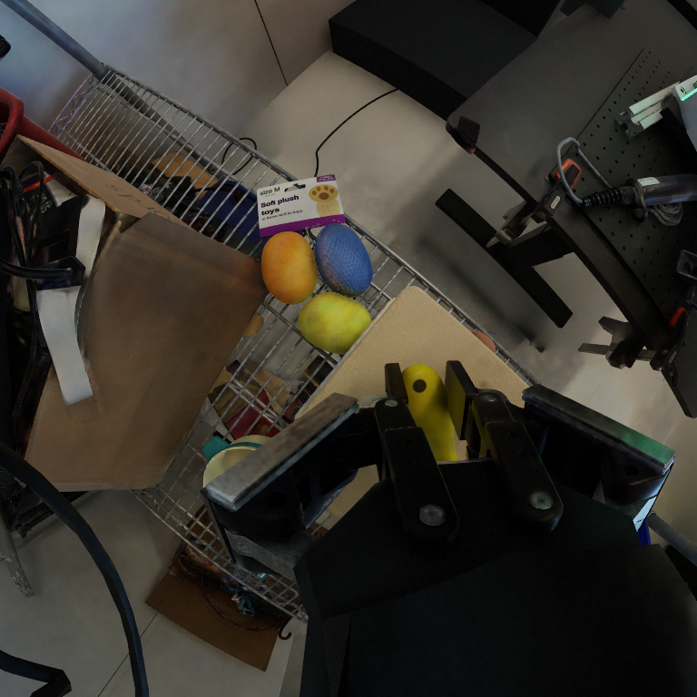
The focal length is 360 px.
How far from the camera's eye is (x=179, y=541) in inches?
43.69

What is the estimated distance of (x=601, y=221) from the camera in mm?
356

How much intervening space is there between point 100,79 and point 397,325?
2.455 ft

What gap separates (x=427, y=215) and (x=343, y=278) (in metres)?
0.86

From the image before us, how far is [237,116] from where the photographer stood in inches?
39.79

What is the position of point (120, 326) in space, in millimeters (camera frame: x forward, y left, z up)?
(289, 215, 21)

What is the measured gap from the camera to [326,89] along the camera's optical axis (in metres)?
1.08

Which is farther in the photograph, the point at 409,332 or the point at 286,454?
the point at 409,332

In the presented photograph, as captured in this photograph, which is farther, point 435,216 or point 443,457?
point 435,216

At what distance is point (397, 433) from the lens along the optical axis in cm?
9.9

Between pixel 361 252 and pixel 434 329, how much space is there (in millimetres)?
195

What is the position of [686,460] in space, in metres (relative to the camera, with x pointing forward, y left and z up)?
(1.114, -1.642, -0.544)

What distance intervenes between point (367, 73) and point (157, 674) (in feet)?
6.82

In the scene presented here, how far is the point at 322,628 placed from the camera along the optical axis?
0.05 meters

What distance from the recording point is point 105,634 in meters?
0.58

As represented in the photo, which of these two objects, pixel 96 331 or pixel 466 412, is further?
pixel 96 331

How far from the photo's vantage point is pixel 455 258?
111.1cm
